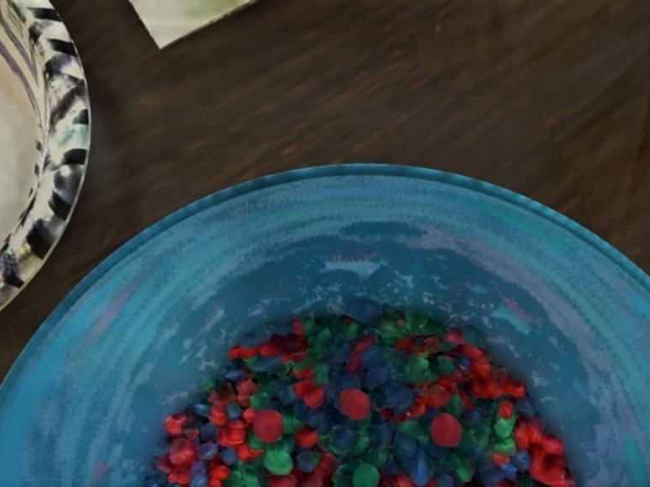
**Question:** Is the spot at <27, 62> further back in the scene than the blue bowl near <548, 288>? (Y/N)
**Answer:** Y.

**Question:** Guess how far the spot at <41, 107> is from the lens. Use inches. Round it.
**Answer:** 9 inches.

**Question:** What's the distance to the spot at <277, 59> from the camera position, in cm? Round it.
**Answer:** 26 centimetres.

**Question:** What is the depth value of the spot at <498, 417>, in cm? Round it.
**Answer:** 19 centimetres.

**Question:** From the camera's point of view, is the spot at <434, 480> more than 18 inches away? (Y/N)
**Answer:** N.

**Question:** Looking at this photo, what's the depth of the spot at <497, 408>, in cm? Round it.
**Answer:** 20 centimetres.

